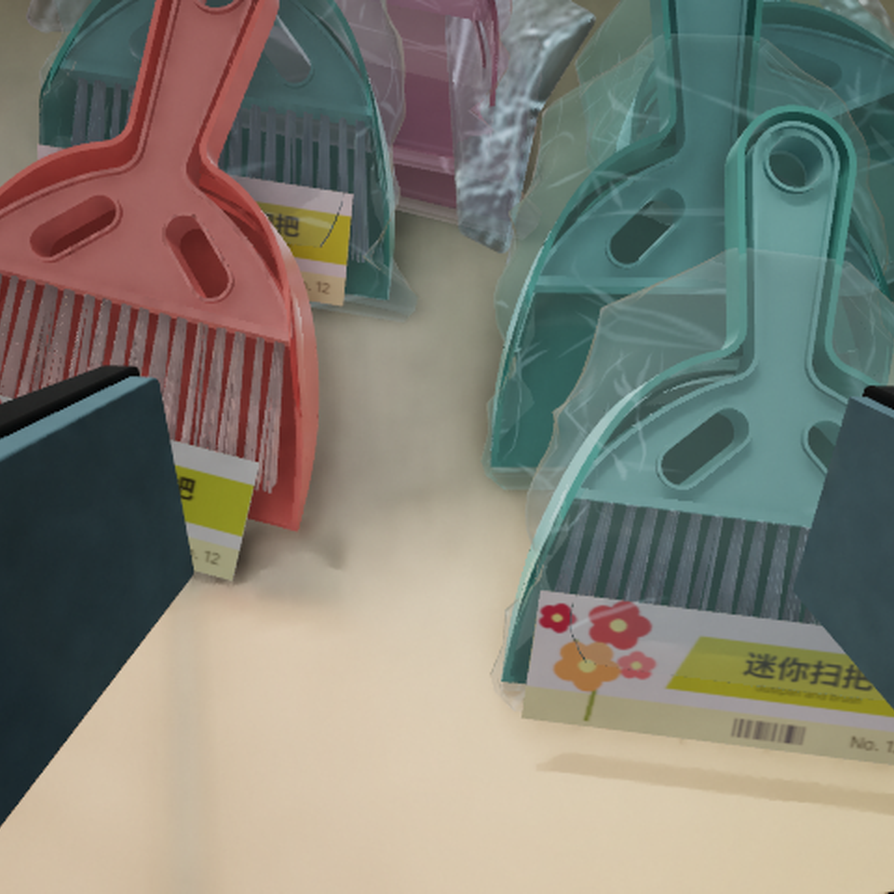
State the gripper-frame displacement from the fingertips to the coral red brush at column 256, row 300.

left: 7.1cm, up: 0.7cm and forward: 11.7cm

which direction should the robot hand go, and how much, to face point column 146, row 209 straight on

left: 10.9cm and up: 3.4cm

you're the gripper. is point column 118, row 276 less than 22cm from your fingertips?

yes

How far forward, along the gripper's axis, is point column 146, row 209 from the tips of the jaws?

13.2cm

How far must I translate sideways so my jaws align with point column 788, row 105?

right: 9.5cm

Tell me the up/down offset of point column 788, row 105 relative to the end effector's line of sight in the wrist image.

up: 6.4cm

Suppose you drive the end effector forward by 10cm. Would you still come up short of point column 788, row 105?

yes

